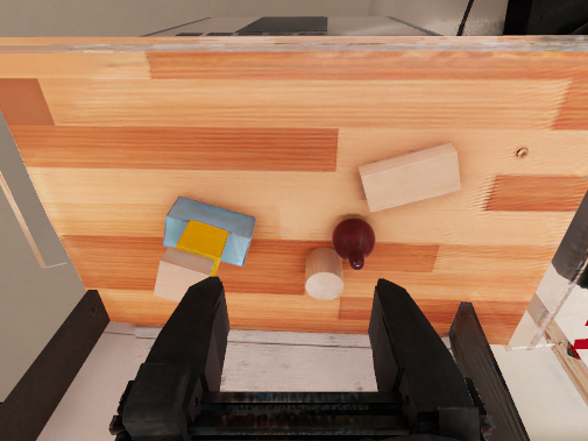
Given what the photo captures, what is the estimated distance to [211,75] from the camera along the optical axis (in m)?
0.216

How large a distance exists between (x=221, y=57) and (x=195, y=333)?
0.168 m

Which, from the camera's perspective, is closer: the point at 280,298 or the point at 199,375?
the point at 199,375

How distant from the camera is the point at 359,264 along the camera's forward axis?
0.775 ft

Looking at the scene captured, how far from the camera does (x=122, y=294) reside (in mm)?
326

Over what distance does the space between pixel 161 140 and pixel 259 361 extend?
20.4 centimetres

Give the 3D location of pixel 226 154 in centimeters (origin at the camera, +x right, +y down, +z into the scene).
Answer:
(-4.7, -4.6, 24.4)

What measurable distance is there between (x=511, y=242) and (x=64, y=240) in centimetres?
35.8

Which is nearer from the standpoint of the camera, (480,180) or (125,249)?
(480,180)

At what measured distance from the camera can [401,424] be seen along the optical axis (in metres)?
0.092

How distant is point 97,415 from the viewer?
27.3 centimetres

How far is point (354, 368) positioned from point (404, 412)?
22.7cm

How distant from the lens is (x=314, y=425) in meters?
0.092

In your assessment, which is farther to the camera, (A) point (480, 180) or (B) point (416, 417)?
(A) point (480, 180)

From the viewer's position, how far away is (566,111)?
0.217 meters

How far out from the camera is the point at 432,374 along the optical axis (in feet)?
0.308

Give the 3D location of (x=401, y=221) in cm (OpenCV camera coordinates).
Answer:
(8.0, 0.1, 26.7)
